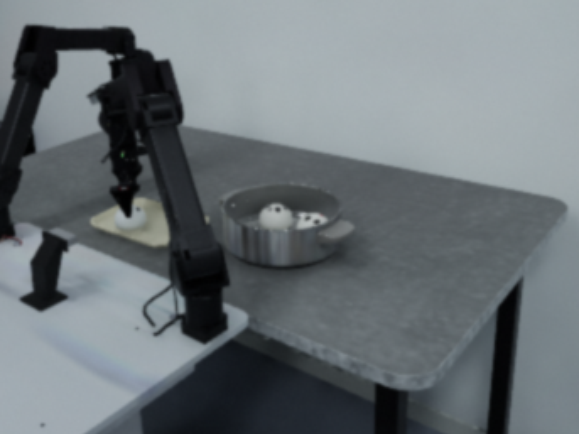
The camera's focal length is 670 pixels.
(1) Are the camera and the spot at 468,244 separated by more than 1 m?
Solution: Yep.
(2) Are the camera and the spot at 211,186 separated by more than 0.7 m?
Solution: Yep.
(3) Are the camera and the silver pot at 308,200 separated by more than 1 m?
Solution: Yep.
